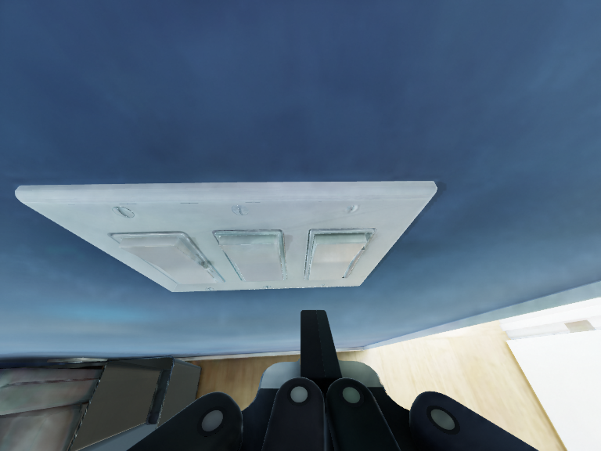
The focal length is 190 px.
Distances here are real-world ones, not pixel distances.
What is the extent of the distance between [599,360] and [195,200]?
1485mm

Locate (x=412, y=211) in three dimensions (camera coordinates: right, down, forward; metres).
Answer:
(0.049, -0.006, 0.085)

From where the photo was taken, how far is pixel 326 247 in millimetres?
97

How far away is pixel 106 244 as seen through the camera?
9.6 centimetres

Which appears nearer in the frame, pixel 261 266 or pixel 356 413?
pixel 356 413

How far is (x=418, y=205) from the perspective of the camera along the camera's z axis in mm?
82

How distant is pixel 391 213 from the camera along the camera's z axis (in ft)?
0.281

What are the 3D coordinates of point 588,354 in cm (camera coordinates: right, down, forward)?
(116.4, 52.1, 78.3)

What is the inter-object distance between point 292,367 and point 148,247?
8.2cm

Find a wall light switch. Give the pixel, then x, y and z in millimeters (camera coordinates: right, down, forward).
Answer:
(339, 203), at (16, -9, 79)

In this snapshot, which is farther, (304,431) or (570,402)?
(570,402)

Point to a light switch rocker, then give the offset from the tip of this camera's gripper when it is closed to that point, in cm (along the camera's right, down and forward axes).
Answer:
(257, 253), offset (-2.9, -3.6, 1.0)

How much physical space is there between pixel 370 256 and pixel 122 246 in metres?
0.129

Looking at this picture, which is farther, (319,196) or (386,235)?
(386,235)

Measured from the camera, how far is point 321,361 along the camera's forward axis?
0.061 meters

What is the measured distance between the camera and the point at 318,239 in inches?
3.71

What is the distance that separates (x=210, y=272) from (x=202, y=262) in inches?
0.70

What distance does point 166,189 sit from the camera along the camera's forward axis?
73 millimetres

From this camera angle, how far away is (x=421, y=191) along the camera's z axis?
7.8 centimetres
